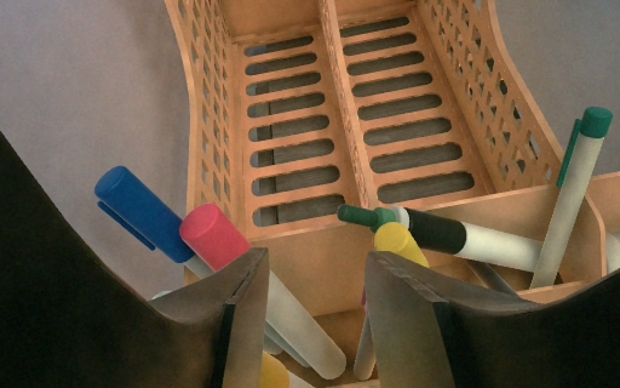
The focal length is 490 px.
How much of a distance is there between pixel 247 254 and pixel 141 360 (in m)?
0.080

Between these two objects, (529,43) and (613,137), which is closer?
(613,137)

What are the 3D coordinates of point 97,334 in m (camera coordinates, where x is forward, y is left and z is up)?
(0.028, 0.012, -0.008)

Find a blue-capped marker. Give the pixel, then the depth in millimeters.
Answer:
(115, 187), 163 millimeters

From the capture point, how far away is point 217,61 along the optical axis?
1.110ft

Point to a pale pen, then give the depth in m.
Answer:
(573, 175), 0.183 m

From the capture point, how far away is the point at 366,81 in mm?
369

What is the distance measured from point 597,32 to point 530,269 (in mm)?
122

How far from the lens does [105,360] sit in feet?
0.096

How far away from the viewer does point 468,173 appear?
1.022ft

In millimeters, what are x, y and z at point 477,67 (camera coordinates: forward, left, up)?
(288, -99, 74)

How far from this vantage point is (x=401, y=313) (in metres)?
0.089

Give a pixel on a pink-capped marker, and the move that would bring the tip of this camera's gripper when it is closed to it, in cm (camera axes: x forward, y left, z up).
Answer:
[280, 311], offset (8.1, 1.6, -3.7)

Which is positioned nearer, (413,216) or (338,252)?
(413,216)

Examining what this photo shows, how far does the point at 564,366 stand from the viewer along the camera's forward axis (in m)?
0.039

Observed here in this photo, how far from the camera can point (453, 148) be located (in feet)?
1.066

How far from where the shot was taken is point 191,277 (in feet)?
0.658

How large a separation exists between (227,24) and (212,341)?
15.00 inches

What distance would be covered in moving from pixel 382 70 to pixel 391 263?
0.290 meters

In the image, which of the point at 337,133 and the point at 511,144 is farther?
the point at 337,133
